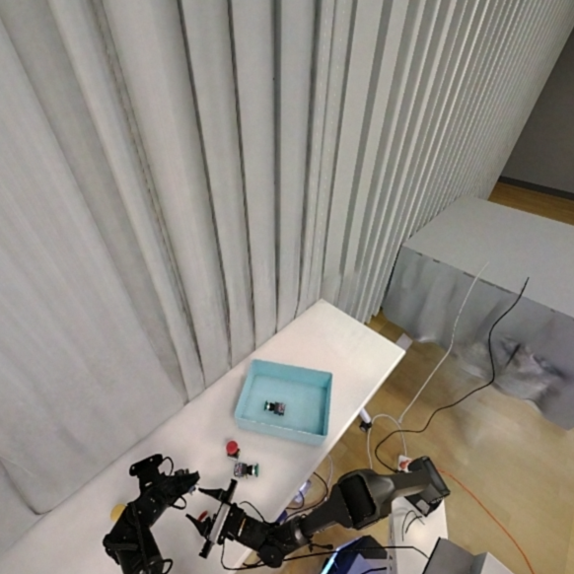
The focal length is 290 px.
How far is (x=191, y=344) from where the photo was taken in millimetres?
941

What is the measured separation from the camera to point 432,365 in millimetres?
2103

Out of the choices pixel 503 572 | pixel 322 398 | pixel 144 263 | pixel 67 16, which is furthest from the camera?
pixel 322 398

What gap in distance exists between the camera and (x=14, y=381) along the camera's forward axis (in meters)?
0.583

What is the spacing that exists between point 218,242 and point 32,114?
1.467 feet

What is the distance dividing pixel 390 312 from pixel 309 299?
119.1 cm

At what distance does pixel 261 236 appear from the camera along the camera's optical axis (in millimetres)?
944

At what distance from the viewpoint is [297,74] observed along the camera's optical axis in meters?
0.728

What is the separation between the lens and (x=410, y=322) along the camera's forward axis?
224.8cm

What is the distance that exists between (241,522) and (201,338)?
49.6 centimetres

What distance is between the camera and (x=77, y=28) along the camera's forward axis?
0.399 metres

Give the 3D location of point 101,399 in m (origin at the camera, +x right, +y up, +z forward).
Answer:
(-0.499, -0.302, 0.778)

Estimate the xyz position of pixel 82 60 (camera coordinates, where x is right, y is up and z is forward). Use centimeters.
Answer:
(-29.8, 33.0, 41.2)

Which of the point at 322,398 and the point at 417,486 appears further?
the point at 322,398

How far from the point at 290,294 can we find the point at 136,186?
785mm

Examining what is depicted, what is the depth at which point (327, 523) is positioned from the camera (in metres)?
0.638

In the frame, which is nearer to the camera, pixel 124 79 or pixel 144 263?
pixel 124 79
